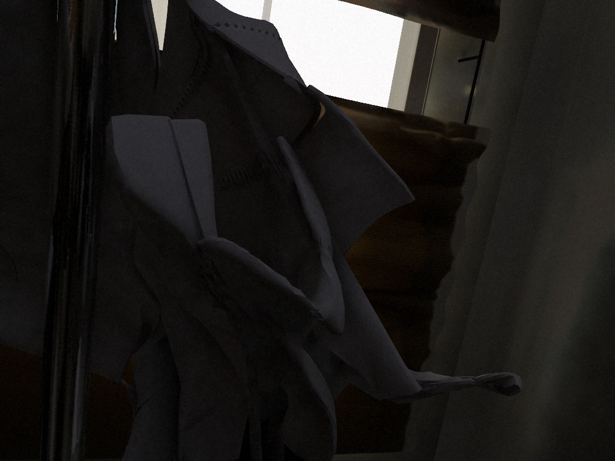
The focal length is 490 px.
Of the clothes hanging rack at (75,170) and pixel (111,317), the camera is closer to the clothes hanging rack at (75,170).
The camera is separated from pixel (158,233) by 78 mm.
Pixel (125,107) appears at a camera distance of 218 mm.
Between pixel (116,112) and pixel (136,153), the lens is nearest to pixel (136,153).
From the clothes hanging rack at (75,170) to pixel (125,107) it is 44 mm.
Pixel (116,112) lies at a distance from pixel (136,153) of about 158 mm.
